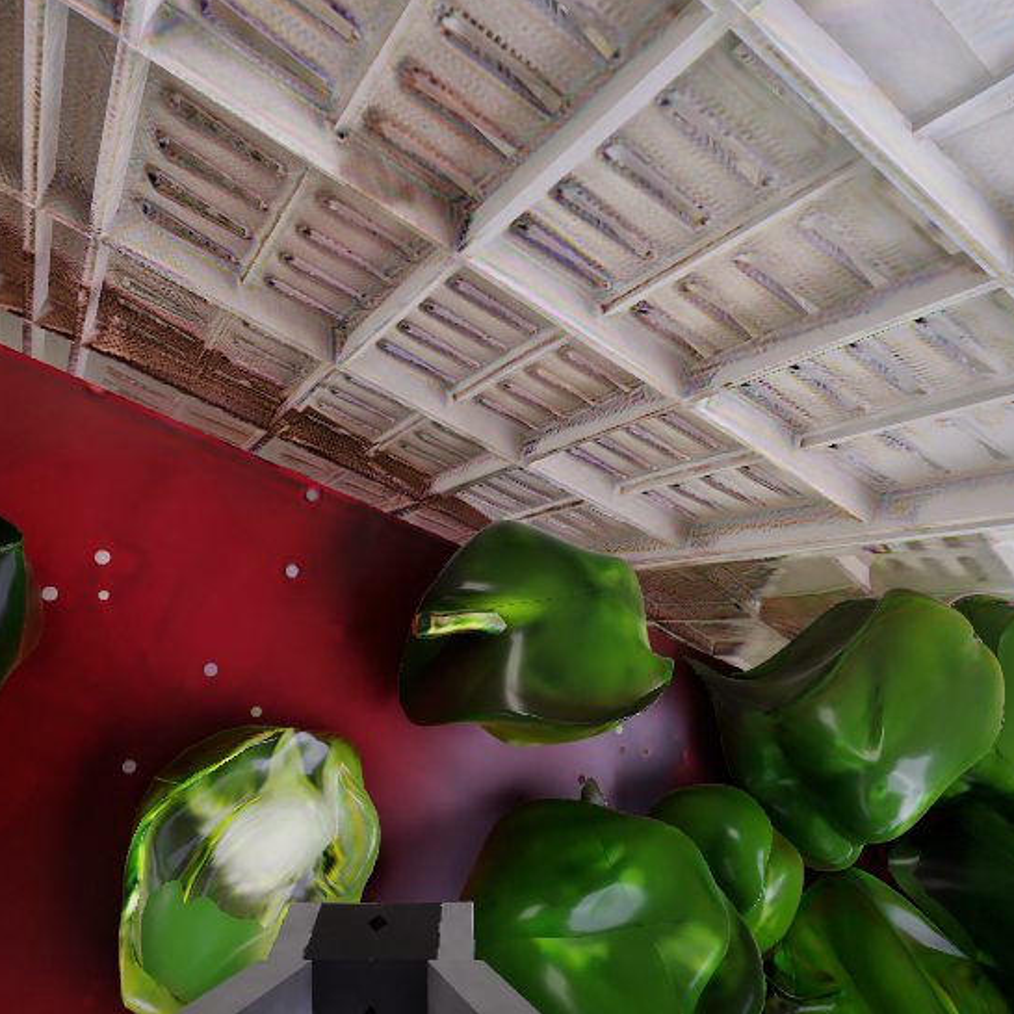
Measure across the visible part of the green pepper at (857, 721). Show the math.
Physical size ≈ 11.8 cm
Endpoints: (731, 775), (998, 662)
Size in the image = √((998 − 731)² + (775 − 662)²) = 290 px
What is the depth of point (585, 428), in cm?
24.5
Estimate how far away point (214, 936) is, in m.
0.219
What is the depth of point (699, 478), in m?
0.271
